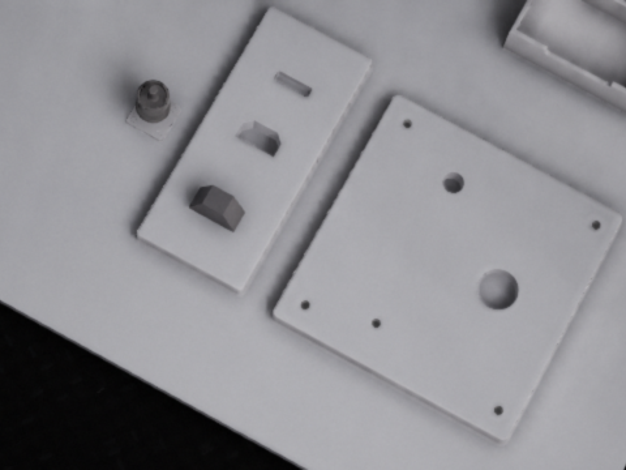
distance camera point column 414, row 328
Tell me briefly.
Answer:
Point column 414, row 328 sits 35.6 in from the camera.
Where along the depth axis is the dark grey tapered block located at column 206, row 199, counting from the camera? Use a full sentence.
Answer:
Relative to the camera, the dark grey tapered block located at column 206, row 199 sits at a depth of 35.2 in.
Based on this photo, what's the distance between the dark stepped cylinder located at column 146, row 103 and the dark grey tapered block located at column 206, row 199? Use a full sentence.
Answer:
A string stretched from the dark stepped cylinder located at column 146, row 103 to the dark grey tapered block located at column 206, row 199 would measure 1.9 in.
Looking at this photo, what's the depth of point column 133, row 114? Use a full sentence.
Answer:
The distance between the lens and point column 133, row 114 is 36.5 in.
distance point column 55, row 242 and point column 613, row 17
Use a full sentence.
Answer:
A string stretched from point column 55, row 242 to point column 613, row 17 would measure 10.3 in.
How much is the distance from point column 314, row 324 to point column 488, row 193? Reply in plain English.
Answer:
Straight-line distance, point column 314, row 324 to point column 488, row 193: 3.7 in.
